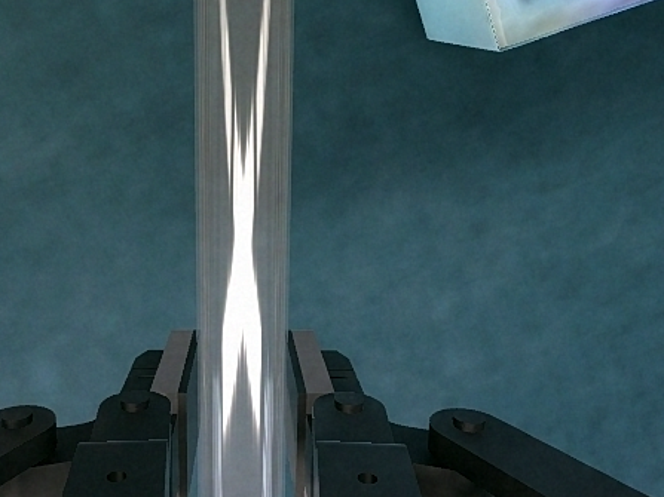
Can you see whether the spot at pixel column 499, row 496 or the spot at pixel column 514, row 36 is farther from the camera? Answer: the spot at pixel column 514, row 36
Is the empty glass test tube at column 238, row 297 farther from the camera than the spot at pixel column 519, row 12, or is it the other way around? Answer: the spot at pixel column 519, row 12
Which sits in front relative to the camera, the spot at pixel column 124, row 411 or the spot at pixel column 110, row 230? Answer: the spot at pixel column 124, row 411
